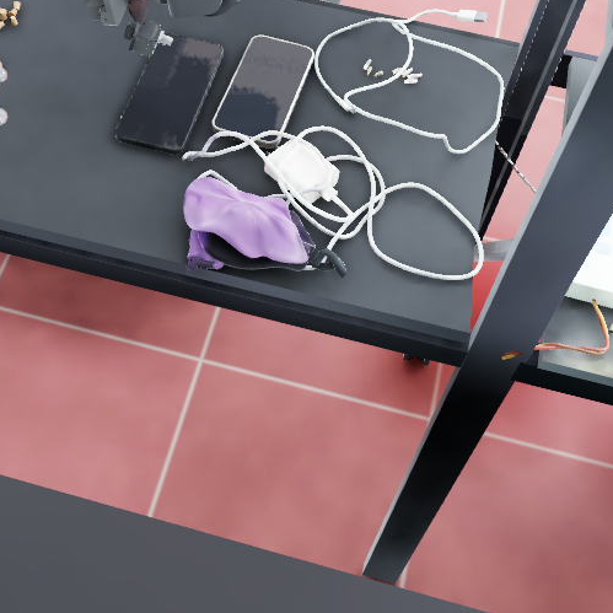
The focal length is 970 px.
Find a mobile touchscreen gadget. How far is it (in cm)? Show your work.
Location: (278, 80)
Opposite edges: (232, 77), (296, 103)
Span in pixels = √((296 − 232)² + (103 − 77)²) = 69 px
Real span ≈ 7.5 cm
Distance = focal length × real span / span in pixels = 970 × 7.5 / 69 = 105.4 cm
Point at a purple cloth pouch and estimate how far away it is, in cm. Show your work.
Location: (234, 235)
Opposite edges: (187, 223), (302, 224)
Span in pixels = √((302 − 187)² + (224 − 223)²) = 115 px
Real span ≈ 10.8 cm
Distance = focal length × real span / span in pixels = 970 × 10.8 / 115 = 91.1 cm
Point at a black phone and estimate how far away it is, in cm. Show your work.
Location: (165, 91)
Opposite edges: (138, 79), (201, 106)
Span in pixels = √((201 − 138)² + (106 − 79)²) = 69 px
Real span ≈ 7.6 cm
Distance = focal length × real span / span in pixels = 970 × 7.6 / 69 = 106.8 cm
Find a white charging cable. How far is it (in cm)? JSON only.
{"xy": [370, 204], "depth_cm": 94.2}
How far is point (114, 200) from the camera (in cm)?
94.9
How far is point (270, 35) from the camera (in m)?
1.082
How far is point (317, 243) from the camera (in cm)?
92.8
